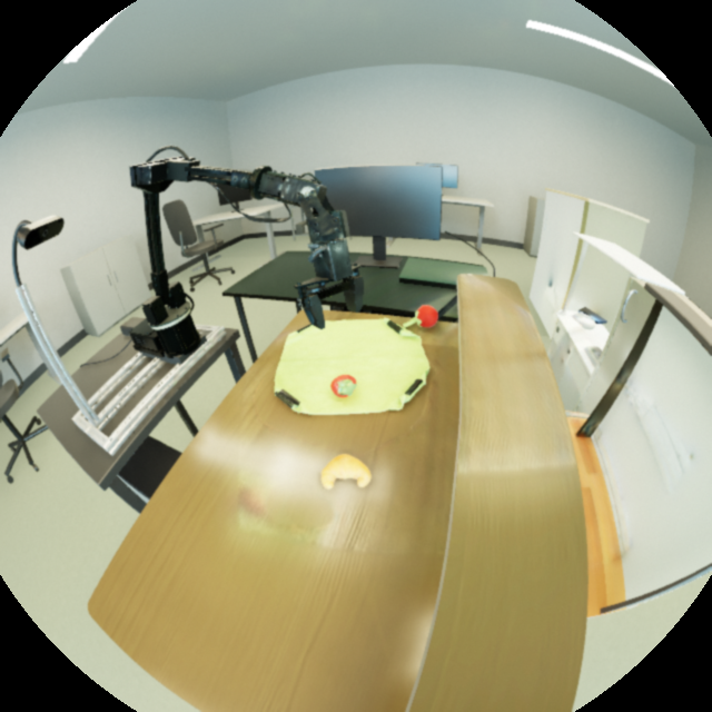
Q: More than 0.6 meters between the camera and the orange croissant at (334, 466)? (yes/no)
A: no
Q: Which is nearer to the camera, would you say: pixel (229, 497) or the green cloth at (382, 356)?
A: pixel (229, 497)
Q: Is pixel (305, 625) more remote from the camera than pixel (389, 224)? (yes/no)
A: no
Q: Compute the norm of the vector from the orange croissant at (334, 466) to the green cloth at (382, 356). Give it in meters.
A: 0.269 meters
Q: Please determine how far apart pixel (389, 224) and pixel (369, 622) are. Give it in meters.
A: 1.286 meters
